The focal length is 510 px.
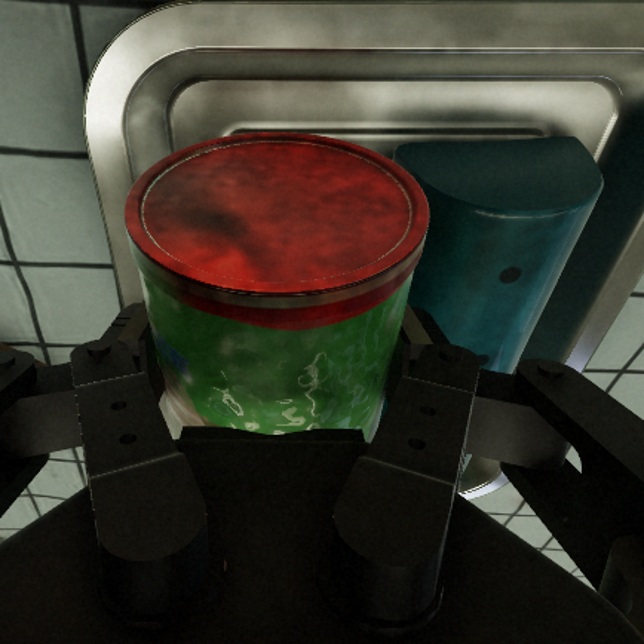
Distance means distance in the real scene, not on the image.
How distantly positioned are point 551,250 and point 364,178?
0.059 metres

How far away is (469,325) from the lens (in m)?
0.163

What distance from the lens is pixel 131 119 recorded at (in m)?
0.133

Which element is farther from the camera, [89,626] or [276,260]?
[276,260]

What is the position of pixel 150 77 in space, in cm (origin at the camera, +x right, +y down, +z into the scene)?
(-4.6, -6.6, 12.6)

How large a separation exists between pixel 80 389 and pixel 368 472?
0.050 metres

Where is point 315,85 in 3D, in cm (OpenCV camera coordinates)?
(-0.2, -7.1, 14.5)

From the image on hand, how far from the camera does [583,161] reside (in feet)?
0.503

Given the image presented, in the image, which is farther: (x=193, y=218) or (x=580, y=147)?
(x=580, y=147)

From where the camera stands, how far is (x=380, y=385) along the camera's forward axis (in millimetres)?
128

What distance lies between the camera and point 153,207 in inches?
4.17

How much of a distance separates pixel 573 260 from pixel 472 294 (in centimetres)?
6.6

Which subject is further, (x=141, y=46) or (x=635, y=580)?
(x=141, y=46)

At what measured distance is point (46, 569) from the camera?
6.1 centimetres

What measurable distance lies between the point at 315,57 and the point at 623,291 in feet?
0.461

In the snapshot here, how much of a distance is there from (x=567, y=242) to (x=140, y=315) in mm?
117

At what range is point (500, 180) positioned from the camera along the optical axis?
0.145 meters

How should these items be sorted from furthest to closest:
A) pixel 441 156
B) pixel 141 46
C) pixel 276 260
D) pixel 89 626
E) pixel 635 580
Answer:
1. pixel 441 156
2. pixel 141 46
3. pixel 276 260
4. pixel 635 580
5. pixel 89 626

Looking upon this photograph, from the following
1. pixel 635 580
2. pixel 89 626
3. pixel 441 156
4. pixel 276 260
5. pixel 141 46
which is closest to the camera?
pixel 89 626

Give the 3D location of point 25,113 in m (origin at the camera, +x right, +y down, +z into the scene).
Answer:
(-0.092, -0.065, 0.143)

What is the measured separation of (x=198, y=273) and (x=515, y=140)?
12.2cm

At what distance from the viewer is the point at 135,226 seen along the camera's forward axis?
9.8cm

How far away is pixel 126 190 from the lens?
0.147m
